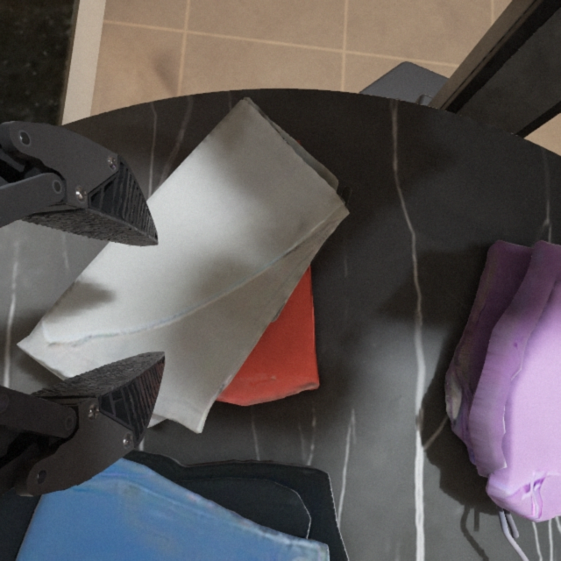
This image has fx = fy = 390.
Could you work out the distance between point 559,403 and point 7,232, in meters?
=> 0.534 m.
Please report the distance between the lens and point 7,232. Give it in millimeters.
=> 369 mm.
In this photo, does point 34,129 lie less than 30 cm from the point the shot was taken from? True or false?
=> True.
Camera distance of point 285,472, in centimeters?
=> 34.0 cm.
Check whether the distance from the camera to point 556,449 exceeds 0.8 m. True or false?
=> False.
